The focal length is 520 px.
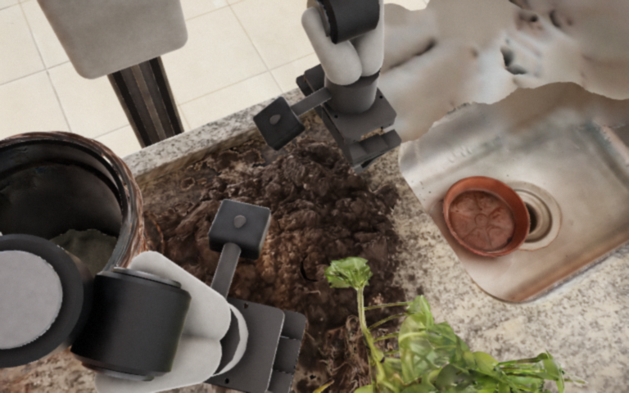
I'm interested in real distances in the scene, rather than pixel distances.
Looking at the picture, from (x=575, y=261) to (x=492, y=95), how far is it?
13.49 inches

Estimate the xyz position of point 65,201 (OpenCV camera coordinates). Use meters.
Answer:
(-0.286, 0.006, 0.599)

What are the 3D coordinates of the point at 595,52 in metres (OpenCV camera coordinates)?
(0.424, -0.217, 0.789)

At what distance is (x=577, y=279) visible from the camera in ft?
2.163

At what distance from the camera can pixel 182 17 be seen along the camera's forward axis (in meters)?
0.742

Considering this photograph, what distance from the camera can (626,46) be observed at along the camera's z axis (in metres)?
0.801

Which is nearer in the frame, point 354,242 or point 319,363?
point 319,363

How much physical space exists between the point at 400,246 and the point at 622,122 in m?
0.509

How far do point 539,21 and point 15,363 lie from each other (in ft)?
2.694

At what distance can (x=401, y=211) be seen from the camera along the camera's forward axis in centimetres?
69.0

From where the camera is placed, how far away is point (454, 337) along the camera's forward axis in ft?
1.410

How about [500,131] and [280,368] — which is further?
[500,131]

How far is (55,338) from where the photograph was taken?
0.252m

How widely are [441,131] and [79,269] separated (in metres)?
0.640

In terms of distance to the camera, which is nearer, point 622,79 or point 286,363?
point 286,363

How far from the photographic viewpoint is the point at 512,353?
0.615 metres

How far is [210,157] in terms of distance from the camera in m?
0.709
